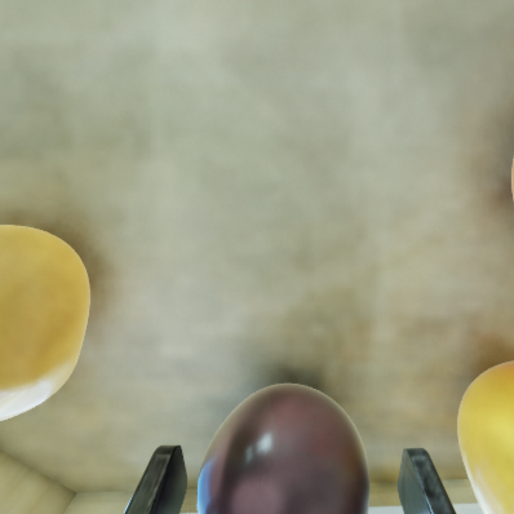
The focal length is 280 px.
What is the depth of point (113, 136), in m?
0.087
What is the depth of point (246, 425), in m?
0.083
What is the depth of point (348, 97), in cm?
8.4
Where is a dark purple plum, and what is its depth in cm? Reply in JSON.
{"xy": [286, 512], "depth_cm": 6.9}
